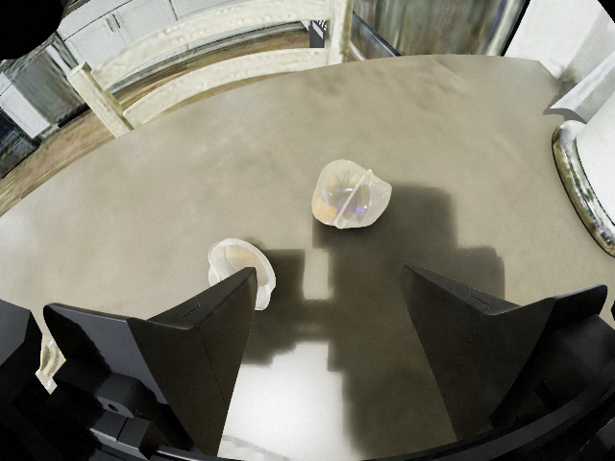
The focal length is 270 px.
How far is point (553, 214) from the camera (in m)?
0.174
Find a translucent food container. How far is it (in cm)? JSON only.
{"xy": [335, 198], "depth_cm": 14.7}
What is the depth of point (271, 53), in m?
0.389
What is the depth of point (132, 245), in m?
0.180
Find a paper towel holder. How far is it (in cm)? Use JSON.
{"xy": [579, 193], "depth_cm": 16.3}
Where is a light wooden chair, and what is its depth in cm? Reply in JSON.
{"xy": [107, 109], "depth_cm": 31.7}
